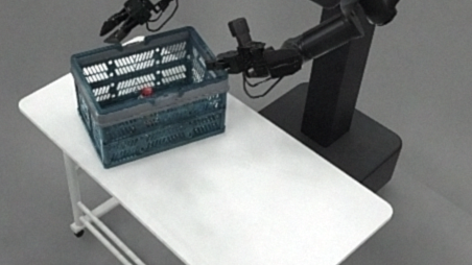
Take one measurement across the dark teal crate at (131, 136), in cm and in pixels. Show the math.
Real size ≈ 37.6 cm
Edge pixels: (139, 41), (167, 150)
Apparent size = √((167 - 139)² + (150 - 41)²) = 113 px
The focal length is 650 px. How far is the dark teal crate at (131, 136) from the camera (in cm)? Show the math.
Distance = focal length · real size / apparent size = 650 · 37.6 / 113 = 216.3 cm
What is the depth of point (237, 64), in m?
1.88
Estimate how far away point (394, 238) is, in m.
2.85
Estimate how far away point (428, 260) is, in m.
2.77
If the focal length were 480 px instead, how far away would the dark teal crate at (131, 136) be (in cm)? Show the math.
Distance = focal length · real size / apparent size = 480 · 37.6 / 113 = 159.7 cm
